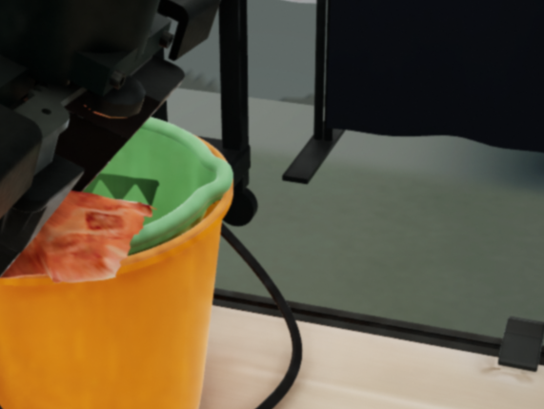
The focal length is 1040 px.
Euclidean distance point (x=187, y=148) to the orange halloween bucket @ (x=16, y=398) - 15.7 cm
point (x=168, y=260)/point (x=60, y=49) closer to camera - point (x=60, y=49)
estimated depth of the orange halloween bucket @ (x=16, y=398) - 49.5 cm
point (x=108, y=31) depth (from camera) - 31.4 cm
camera distance difference point (x=1, y=306) vs point (x=24, y=104) - 15.3 cm
